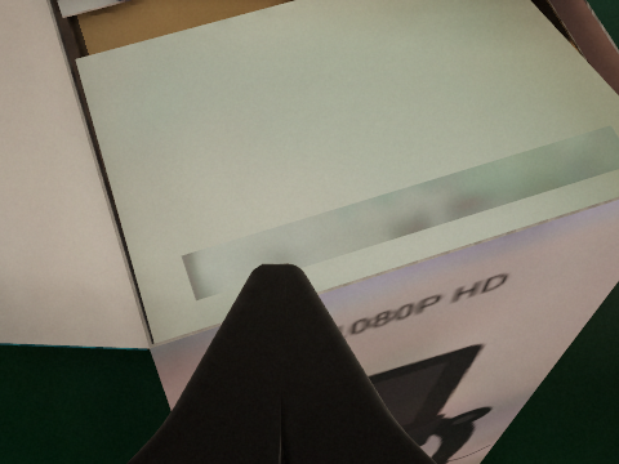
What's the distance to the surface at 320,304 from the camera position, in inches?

approximately 3.2 inches

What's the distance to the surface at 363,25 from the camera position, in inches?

approximately 7.7 inches

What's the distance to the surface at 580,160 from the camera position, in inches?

approximately 7.1 inches

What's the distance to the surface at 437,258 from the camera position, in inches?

approximately 6.7 inches

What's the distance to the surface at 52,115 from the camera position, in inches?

approximately 7.0 inches

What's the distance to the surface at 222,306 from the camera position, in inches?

approximately 6.5 inches

